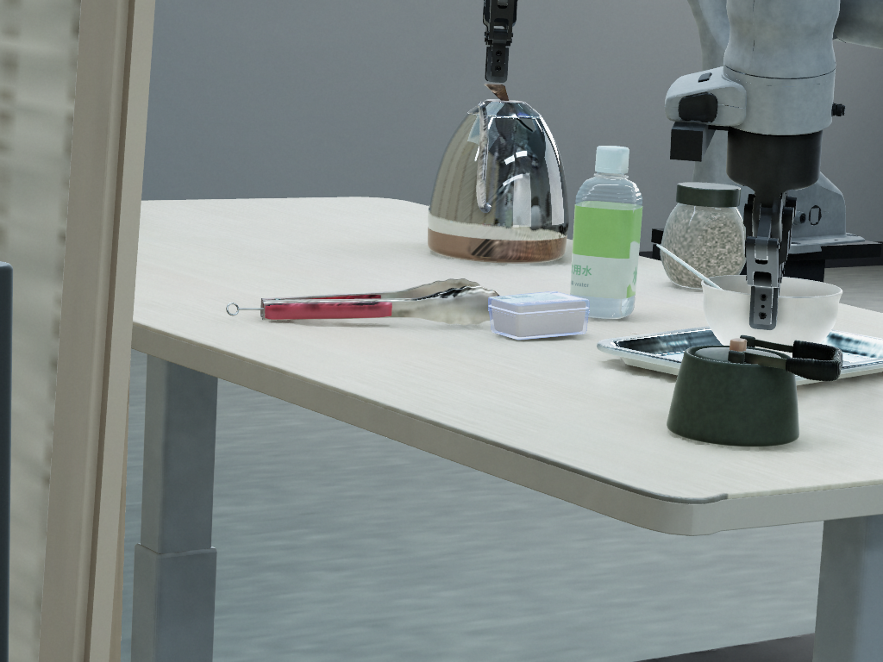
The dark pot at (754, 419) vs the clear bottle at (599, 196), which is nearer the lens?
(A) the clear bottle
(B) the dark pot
(B)
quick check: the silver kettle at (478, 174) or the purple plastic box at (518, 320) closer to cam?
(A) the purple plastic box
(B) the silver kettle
(A)
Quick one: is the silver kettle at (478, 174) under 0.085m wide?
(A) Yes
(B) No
(B)
